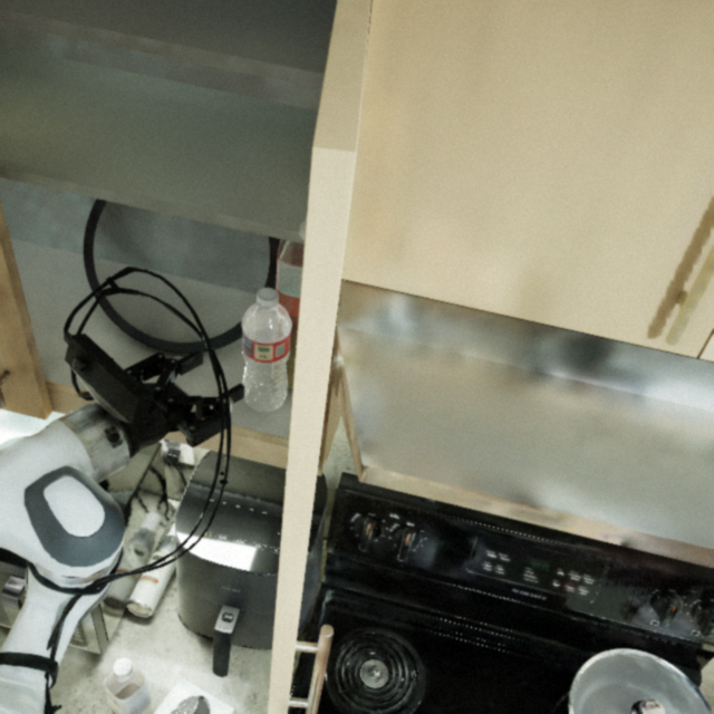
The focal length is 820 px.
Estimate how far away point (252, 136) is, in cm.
102.2
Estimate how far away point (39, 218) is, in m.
1.327
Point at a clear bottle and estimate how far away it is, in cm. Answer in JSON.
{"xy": [272, 375], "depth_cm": 110.2}
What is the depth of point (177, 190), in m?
0.924
